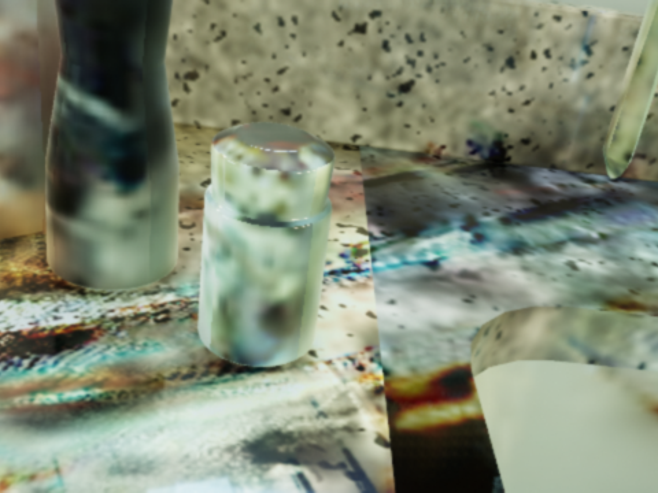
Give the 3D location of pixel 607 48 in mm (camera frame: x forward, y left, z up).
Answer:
(464, -168, 119)

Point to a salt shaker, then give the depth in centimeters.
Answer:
(272, 218), 25.3 centimeters

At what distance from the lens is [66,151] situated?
288 millimetres

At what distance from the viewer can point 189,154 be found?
0.450 metres

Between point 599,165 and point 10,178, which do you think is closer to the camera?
point 10,178

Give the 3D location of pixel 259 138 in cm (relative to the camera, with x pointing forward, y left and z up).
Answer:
(25.7, 2.3, 3.6)

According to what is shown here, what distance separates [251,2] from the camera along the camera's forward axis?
450 millimetres

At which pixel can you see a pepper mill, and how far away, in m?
(96, 244), 0.299 m

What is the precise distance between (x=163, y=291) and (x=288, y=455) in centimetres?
10.4

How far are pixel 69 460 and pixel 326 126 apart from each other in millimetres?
302

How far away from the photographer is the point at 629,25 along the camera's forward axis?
45.7 cm

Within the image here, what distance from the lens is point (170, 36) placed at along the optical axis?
459 millimetres

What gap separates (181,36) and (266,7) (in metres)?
0.054

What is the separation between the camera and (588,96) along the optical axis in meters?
0.477

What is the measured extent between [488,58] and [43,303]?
299 millimetres

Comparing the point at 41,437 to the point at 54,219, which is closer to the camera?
the point at 41,437

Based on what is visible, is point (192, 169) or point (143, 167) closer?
point (143, 167)

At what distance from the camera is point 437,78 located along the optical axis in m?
0.472

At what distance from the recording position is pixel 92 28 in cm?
26.7
